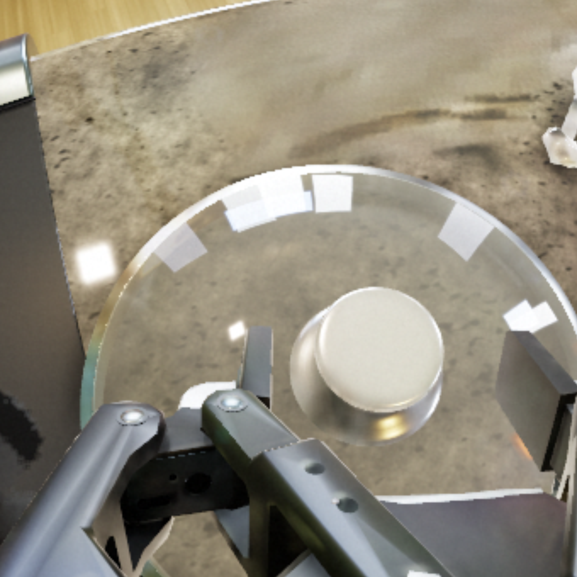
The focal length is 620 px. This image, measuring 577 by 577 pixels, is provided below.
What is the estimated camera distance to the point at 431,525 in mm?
87

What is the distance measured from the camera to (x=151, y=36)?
30.3 centimetres

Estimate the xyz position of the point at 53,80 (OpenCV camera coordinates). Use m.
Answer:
(-0.120, -0.106, 0.288)

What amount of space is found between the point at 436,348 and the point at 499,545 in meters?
0.10

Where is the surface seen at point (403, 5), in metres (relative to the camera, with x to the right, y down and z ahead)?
(0.066, -0.162, 0.324)

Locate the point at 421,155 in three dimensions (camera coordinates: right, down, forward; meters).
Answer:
(0.061, -0.061, 0.275)

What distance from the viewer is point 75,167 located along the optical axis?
26.4cm

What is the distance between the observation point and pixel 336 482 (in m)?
0.09

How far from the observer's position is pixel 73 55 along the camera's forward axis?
0.972ft

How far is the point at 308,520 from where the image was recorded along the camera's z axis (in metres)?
0.08

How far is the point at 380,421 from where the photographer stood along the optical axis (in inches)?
7.24

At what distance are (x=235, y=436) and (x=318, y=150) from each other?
192 mm

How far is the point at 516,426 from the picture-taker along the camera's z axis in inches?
5.84

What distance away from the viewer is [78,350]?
224 mm

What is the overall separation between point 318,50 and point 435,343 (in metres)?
0.19
